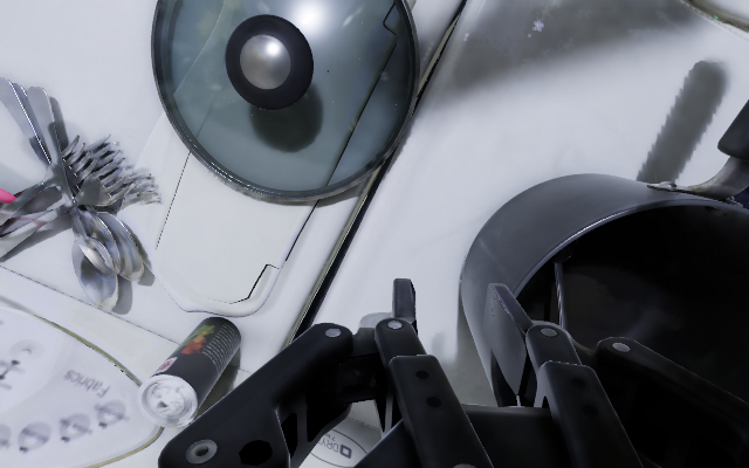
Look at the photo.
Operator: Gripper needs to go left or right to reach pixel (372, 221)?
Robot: left
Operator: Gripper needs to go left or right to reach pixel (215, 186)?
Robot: left
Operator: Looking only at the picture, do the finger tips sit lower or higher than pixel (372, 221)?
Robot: lower
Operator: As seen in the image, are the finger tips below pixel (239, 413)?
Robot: no
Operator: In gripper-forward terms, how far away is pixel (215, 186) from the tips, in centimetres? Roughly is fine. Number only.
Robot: 16
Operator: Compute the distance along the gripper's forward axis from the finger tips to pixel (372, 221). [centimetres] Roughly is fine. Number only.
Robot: 17
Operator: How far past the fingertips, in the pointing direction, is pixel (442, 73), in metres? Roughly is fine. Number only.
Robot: 0.17
